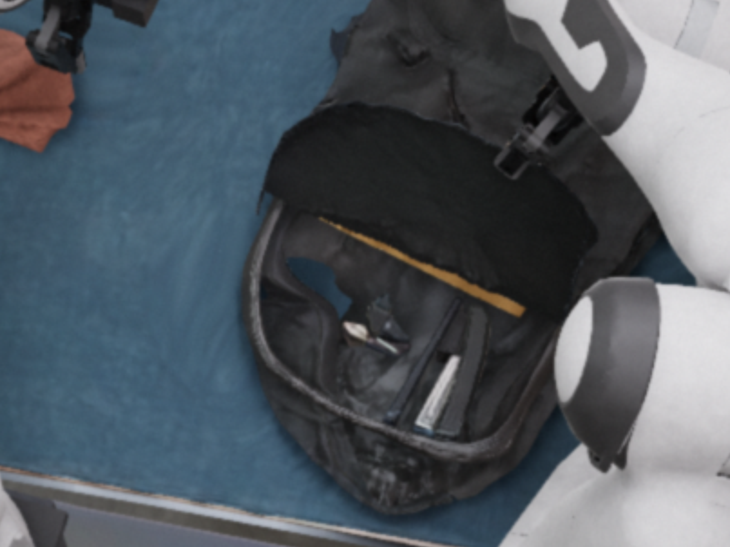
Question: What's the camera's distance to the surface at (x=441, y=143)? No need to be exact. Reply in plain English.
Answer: About 3.0 m from the camera.

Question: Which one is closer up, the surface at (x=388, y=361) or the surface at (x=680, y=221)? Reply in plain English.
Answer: That's the surface at (x=680, y=221).

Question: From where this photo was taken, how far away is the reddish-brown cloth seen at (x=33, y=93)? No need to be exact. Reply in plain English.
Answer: The depth is 3.2 m.

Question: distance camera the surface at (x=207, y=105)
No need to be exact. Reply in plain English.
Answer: Depth: 3.2 m.

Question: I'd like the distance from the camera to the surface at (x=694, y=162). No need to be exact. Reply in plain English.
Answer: The surface at (x=694, y=162) sits about 2.4 m away.

